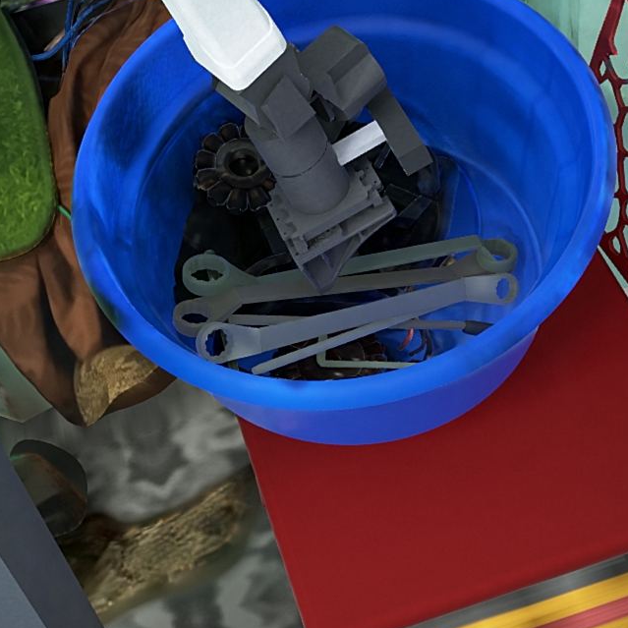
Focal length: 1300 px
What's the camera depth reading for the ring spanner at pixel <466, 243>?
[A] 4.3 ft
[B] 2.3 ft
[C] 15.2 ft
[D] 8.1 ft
A
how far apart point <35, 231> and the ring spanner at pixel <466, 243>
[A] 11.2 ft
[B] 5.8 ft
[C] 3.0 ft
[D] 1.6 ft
D
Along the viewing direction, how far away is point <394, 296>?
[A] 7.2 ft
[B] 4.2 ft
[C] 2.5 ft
B
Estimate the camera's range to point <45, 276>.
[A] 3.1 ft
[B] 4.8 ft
B
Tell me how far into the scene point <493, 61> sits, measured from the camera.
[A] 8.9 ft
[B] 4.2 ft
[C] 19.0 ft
B
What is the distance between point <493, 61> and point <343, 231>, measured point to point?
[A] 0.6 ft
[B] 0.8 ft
B
